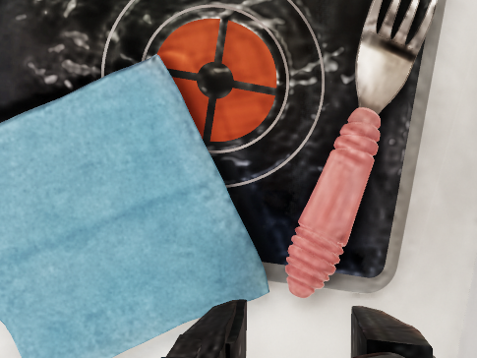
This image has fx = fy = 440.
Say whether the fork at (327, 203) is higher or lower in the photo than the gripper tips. higher
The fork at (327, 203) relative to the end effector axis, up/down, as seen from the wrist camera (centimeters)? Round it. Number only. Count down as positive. -5
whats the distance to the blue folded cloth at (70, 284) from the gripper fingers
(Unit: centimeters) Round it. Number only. 9
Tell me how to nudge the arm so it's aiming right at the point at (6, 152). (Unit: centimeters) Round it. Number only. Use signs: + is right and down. [-11, -7]
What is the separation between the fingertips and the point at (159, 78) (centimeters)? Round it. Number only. 11
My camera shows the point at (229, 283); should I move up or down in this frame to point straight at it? up
